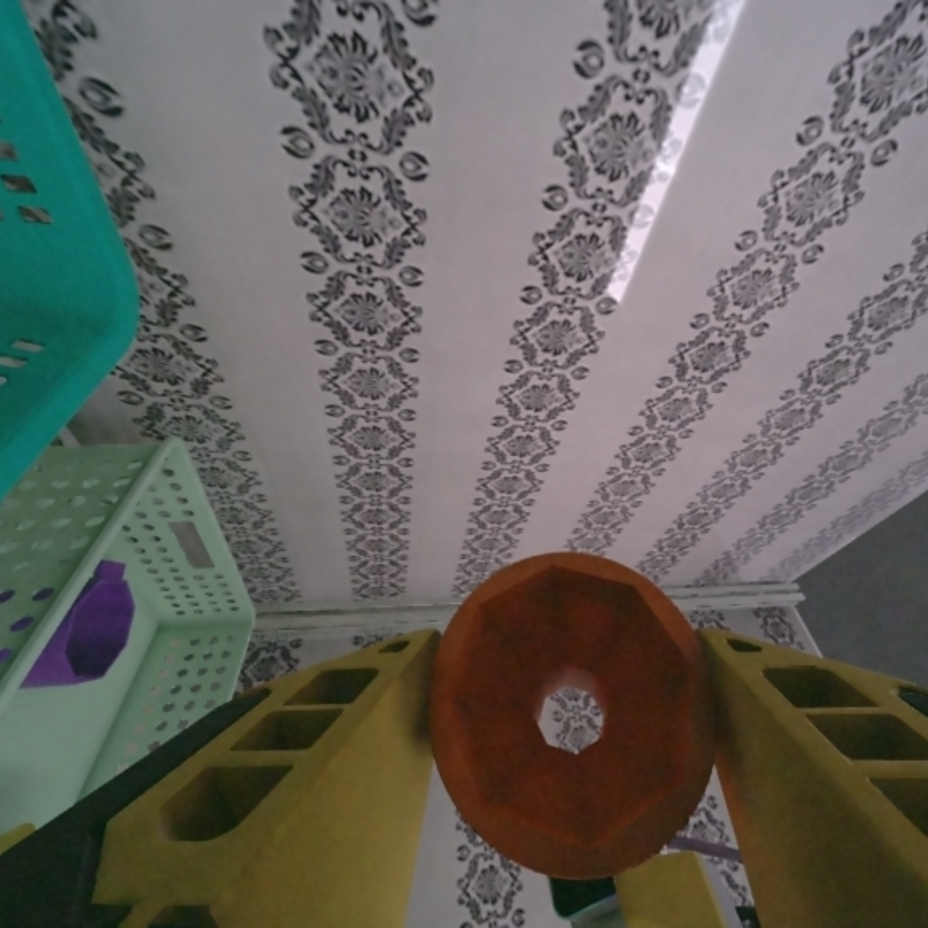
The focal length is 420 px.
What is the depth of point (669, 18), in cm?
19.5
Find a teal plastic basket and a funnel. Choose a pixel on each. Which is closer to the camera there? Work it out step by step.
Teal plastic basket: pixel (23, 287), depth: about 17.6 cm
Funnel: pixel (600, 814), depth: about 7.8 cm
Depths: 7.8 < 17.6
Closer: funnel
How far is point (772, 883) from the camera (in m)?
0.061
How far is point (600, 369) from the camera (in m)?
0.346
